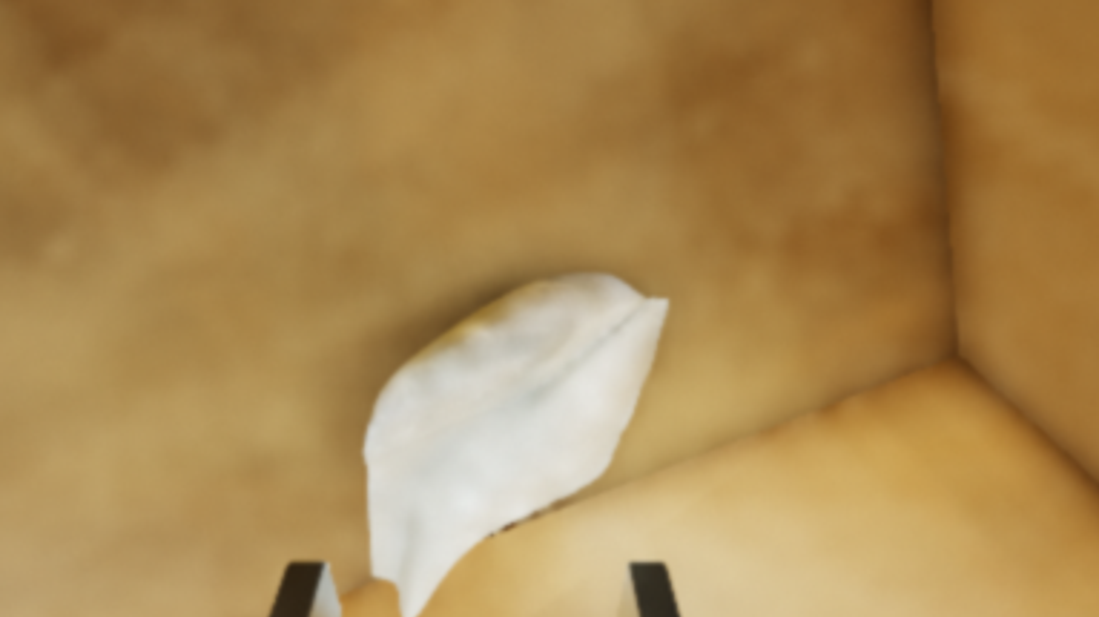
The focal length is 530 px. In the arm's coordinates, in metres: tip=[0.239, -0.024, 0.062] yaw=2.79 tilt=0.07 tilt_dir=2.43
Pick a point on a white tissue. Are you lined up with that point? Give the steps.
White tissue: pixel (515, 446)
Spot straight below the gripper: (477, 502)
Error right in the image ≈ 0.009 m
Error up in the image ≈ 0.012 m
Image right, in the arm's axes = (cos(yaw), sin(yaw)) = (cos(2.79), sin(2.79)) = (-0.939, 0.344)
Image up, in the arm's axes = (-sin(yaw), cos(yaw)) = (-0.344, -0.939)
Move = error right * image right + error up * image up = 0.009 * (-0.939, 0.344) + 0.012 * (-0.344, -0.939) = (-0.013, -0.008) m
New position = tip + move = (0.239, -0.024) + (-0.013, -0.008) = (0.226, -0.032) m
Distance to move = sqrt((-0.013)^2 + (-0.008)^2) = 0.015 m
Lined up (within 0.02 m)? 0.015 < 0.02, so yes
